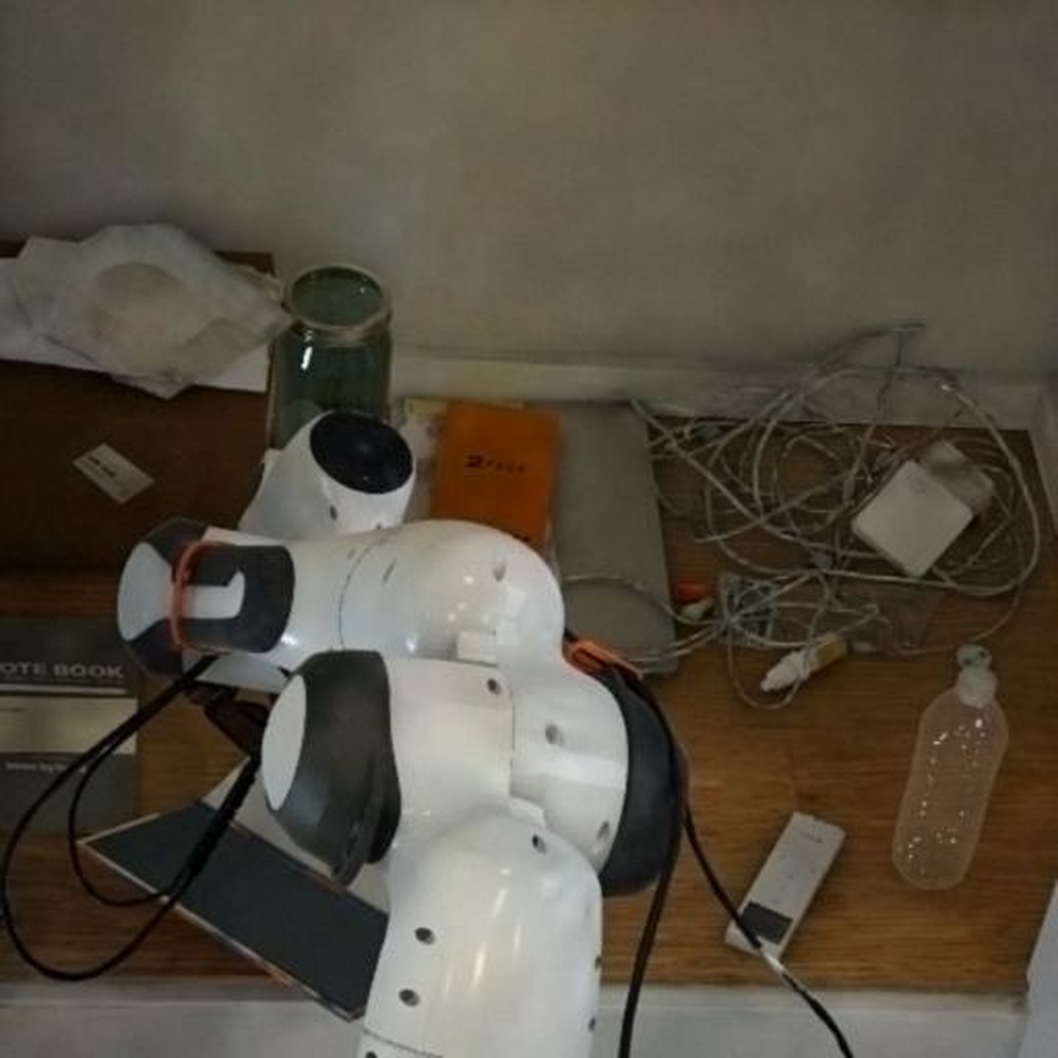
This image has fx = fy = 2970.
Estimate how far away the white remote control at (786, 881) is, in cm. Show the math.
Real size ≈ 4.2 cm
Edge pixels: (762, 868), (813, 896)
Size in pixels = √((813 - 762)² + (896 - 868)²) = 58 px
Distance = focal length × real size / size in pixels = 2970 × 4.2 / 58 = 215.1 cm
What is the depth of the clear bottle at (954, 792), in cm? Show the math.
Real size ≈ 5.7 cm
Edge pixels: (909, 781), (987, 801)
Size in pixels = √((987 - 909)² + (801 - 781)²) = 81 px
Distance = focal length × real size / size in pixels = 2970 × 5.7 / 81 = 209.0 cm
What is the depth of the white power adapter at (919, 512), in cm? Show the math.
Real size ≈ 7.5 cm
Edge pixels: (881, 555), (942, 487)
Size in pixels = √((942 - 881)² + (555 - 487)²) = 91 px
Distance = focal length × real size / size in pixels = 2970 × 7.5 / 91 = 244.8 cm
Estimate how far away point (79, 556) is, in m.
2.324
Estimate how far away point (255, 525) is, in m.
1.933
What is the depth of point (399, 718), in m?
1.446
